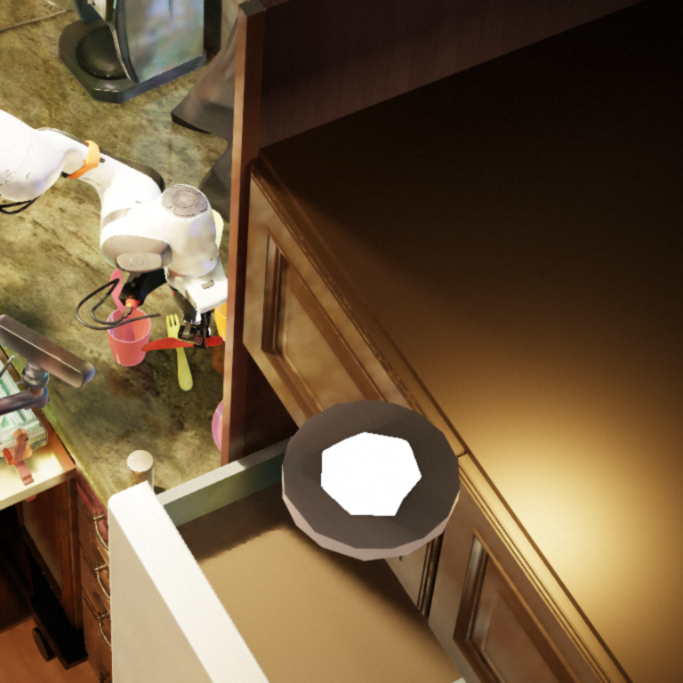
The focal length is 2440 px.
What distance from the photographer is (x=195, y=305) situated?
3807 millimetres

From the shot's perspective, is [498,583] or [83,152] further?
[83,152]

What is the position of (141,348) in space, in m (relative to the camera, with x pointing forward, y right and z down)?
(4.088, -0.335, 0.011)

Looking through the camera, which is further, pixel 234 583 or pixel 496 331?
pixel 234 583

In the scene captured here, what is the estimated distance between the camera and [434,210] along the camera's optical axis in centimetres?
278.8

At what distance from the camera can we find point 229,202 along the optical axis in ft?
14.401

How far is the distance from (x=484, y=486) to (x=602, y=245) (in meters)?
0.355

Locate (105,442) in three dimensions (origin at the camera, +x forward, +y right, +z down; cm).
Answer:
(409.4, -39.6, 16.9)

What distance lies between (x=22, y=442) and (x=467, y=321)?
1.518 m

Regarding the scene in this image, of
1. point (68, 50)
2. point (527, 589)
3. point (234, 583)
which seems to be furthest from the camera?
point (68, 50)

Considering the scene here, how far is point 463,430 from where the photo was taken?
8.560 feet

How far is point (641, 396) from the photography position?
2651mm

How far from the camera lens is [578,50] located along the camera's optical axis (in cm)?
295.0

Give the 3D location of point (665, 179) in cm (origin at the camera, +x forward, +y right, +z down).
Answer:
(283.7, 37.7, -18.9)

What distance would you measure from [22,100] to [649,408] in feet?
7.122

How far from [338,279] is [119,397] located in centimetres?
147.2

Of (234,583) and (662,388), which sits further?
(234,583)

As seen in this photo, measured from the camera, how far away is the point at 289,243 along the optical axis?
2799 mm

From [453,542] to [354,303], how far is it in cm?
28.6

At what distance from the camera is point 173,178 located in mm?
4444

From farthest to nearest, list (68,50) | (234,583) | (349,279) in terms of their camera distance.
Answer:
(68,50) > (234,583) > (349,279)

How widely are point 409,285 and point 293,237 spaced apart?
154 millimetres

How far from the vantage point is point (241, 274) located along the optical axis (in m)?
3.005
